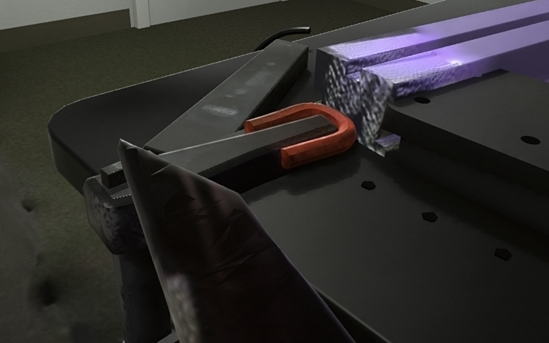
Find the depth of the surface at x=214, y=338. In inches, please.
4.6 inches.
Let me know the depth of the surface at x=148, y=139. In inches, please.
11.5 inches from the camera.
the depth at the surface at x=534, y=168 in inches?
6.5 inches or so.
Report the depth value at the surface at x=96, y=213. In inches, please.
Roughly 6.4 inches from the viewpoint.
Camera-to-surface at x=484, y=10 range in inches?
Roughly 21.4 inches from the viewpoint.
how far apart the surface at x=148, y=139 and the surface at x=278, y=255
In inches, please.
My estimate is 7.2 inches.
